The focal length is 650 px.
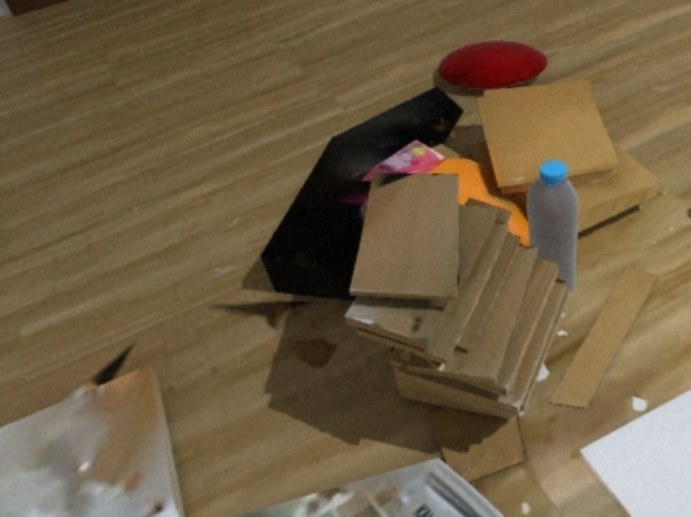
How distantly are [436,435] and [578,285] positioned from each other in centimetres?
30.6

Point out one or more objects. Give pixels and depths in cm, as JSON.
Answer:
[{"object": "brown boards", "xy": [521, 138], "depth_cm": 101.1}, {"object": "flat board", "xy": [485, 441], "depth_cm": 77.8}]

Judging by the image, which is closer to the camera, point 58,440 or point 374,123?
point 58,440

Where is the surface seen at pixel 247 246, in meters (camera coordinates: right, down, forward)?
(-0.167, -0.021, 1.112)

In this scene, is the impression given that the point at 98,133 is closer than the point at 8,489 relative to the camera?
No

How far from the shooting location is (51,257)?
3.922ft

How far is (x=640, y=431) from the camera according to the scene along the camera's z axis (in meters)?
0.753

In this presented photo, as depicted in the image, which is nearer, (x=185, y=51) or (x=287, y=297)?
(x=287, y=297)

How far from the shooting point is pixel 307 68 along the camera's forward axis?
4.910 feet

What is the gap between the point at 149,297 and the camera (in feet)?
3.521

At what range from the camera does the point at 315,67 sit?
58.85 inches

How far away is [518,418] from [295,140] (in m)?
0.742

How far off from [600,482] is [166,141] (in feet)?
3.505

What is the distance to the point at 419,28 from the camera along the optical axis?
5.017 ft

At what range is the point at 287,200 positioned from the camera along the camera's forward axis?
1.177 metres

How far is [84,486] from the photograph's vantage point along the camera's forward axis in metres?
0.817

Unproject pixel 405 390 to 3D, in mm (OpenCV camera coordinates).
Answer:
(76, 167, 829)

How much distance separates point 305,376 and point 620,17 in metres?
1.074
